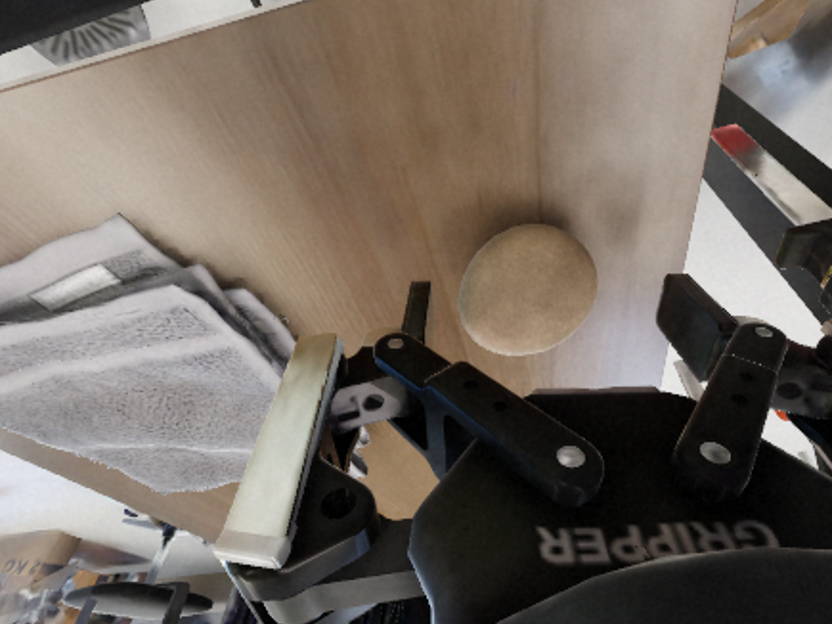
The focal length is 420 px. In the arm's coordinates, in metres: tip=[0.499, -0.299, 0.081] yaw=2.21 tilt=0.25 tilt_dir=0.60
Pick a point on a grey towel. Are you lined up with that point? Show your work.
Grey towel: at (60, 341)
Where the gripper would land: (536, 256)
Offset right in the picture ≈ -0.208 m
Offset up in the picture ≈ -0.026 m
Picture right, in the arm's axes = (cos(yaw), sin(yaw)) = (cos(2.21), sin(2.21)) = (-0.597, 0.803)
Picture up, in the arm's axes = (-sin(yaw), cos(yaw)) = (-0.803, -0.597)
Move = offset right × picture right + offset up × picture up = -0.208 × (-0.597, 0.803) + (-0.026) × (-0.803, -0.597) = (0.145, -0.152) m
Goal = tip + move = (0.499, -0.299) + (0.145, -0.152) = (0.644, -0.451) m
Length of the move = √(0.145² + (-0.152)²) = 0.210 m
Lined up (within 0.02 m)? 0.210 ≥ 0.02, so no
